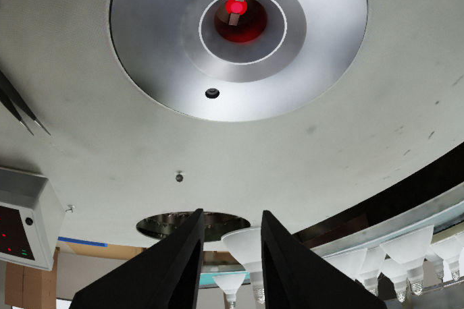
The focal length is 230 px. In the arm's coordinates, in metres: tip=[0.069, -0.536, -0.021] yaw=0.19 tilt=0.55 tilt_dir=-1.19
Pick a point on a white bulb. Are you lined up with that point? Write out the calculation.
White bulb: pixel (414, 249)
Spot straight below the gripper: (224, 122)
Gap right in the image ≈ 0.313 m
Gap up in the image ≈ -0.219 m
Image right, in the arm's axes = (cos(yaw), sin(yaw)) = (cos(0.19), sin(0.19)) = (0.982, 0.189)
Image up, in the arm's axes = (-sin(yaw), cos(yaw)) = (-0.189, 0.982)
Move = gap right × image right + gap up × image up = 0.313 × (0.982, 0.189) + (-0.219) × (-0.189, 0.982) = (0.349, -0.156) m
Target = tip + move = (0.069, -0.536) + (0.349, -0.156) = (0.418, -0.692) m
Length of the move = √(0.349² + (-0.156)²) = 0.382 m
Lined up (within 0.02 m)? 0.382 ≥ 0.02, so no
